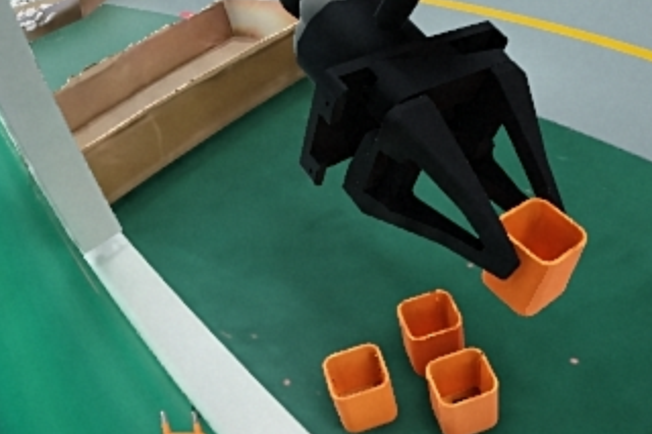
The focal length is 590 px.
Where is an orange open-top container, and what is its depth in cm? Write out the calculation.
Position in the image: (549, 245)
Edge pixels: (507, 305), (554, 206)
Apparent span = √((554 − 507)² + (305 − 206)²) = 110 px
Real span ≈ 4.7 cm
Distance = focal length × real span ÷ apparent span = 590 × 4.7 ÷ 110 = 25.2 cm
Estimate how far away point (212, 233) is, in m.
0.484
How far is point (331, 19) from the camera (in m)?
0.249
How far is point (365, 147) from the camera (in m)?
0.241
